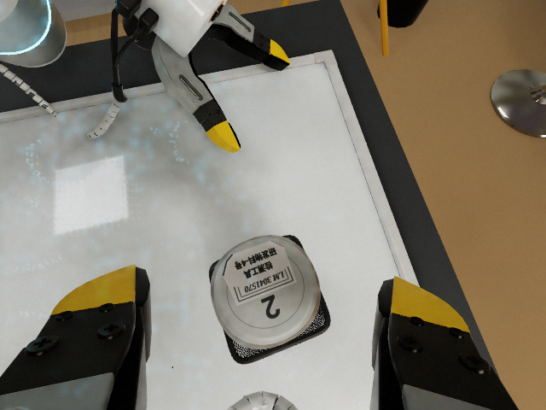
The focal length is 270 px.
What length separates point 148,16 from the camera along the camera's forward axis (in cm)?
25.0

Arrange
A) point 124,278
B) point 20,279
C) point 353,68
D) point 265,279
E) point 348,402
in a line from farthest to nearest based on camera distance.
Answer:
point 353,68, point 20,279, point 348,402, point 265,279, point 124,278

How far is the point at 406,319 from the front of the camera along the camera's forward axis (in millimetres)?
75

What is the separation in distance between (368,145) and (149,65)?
376 mm

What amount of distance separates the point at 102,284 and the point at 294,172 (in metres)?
0.300

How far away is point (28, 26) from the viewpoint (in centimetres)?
27.4

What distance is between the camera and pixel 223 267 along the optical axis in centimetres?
12.3

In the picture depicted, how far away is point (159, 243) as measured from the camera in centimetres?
34.0

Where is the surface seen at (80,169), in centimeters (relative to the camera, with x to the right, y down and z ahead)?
(-26.9, -5.0, 37.6)

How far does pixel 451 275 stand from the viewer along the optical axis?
328 millimetres

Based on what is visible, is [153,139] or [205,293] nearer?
[205,293]

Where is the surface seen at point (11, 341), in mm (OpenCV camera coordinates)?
(-301, 156, 309)

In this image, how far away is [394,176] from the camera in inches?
14.62

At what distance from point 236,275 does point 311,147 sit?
289 mm

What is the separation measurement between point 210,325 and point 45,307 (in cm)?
19.9

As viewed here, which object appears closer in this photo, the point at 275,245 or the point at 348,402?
the point at 275,245

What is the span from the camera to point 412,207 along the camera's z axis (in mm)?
356
